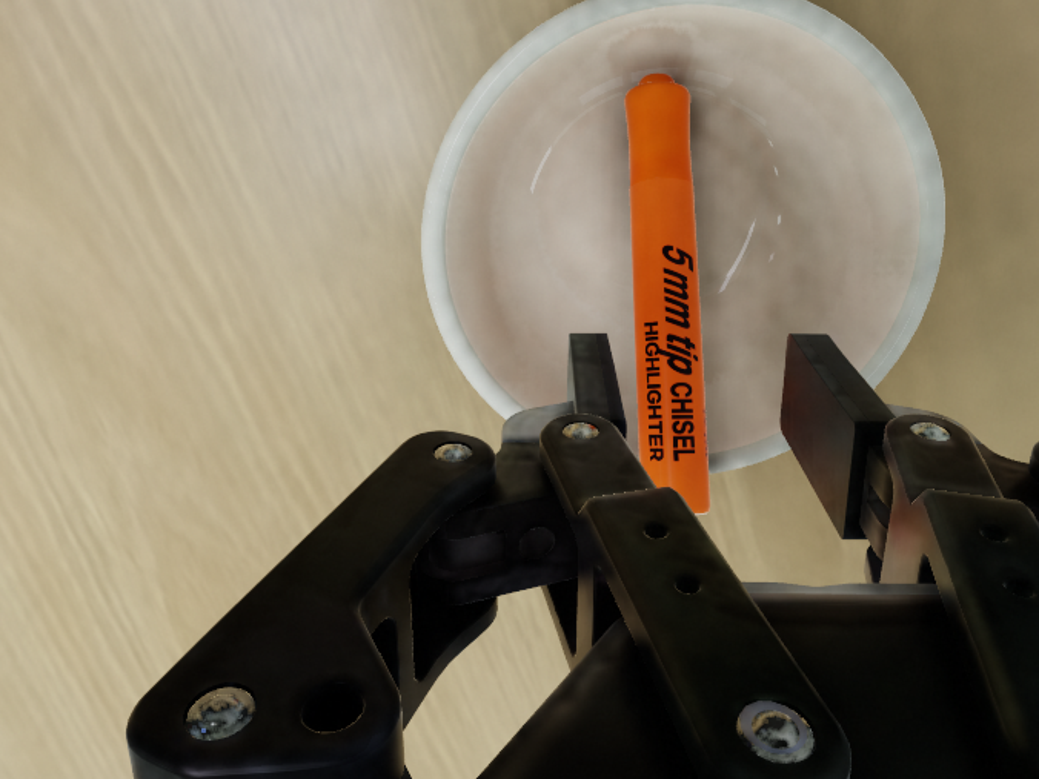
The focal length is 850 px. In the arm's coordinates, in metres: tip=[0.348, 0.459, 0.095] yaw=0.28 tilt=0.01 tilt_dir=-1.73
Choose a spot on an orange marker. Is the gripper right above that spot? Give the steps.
Orange marker: pixel (657, 218)
Where the gripper would land: (654, 279)
Offset right in the picture ≈ 0.001 m
Offset up in the picture ≈ 0.014 m
Picture right, in the arm's axes = (cos(yaw), sin(yaw)) = (cos(0.28), sin(0.28)) = (0.961, 0.276)
Picture up, in the arm's axes = (-sin(yaw), cos(yaw)) = (-0.276, 0.961)
Move = offset right × picture right + offset up × picture up = 0.001 × (0.961, 0.276) + 0.014 × (-0.276, 0.961) = (-0.003, 0.014) m
Target = tip + move = (0.348, 0.459) + (-0.003, 0.014) = (0.345, 0.473) m
Length of the move = √((-0.003)² + 0.014²) = 0.014 m
Lined up (within 0.02 m)? 0.014 < 0.02, so yes
